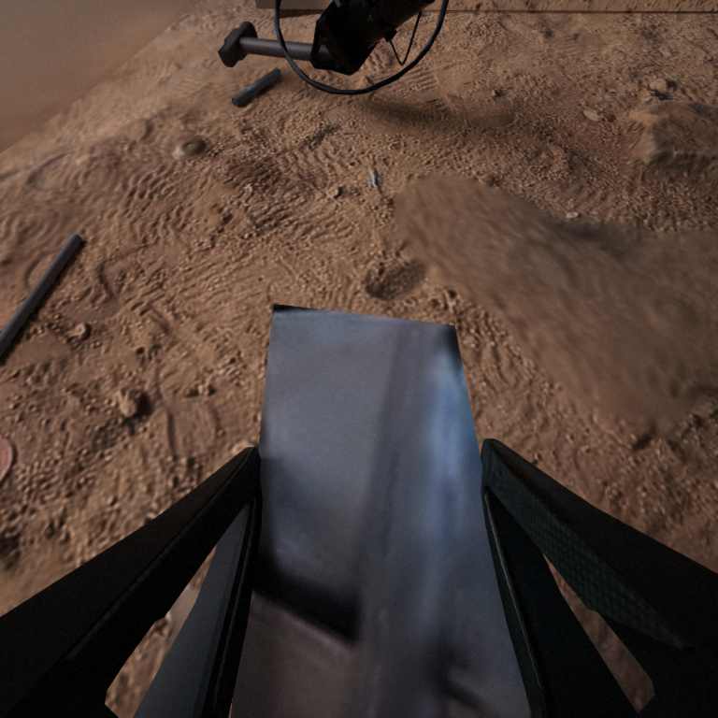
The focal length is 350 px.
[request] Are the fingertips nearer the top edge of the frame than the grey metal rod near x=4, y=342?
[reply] no
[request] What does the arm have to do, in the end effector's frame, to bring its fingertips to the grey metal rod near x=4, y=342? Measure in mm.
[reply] left 362; down 84; forward 245
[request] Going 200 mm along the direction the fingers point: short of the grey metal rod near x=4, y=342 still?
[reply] yes
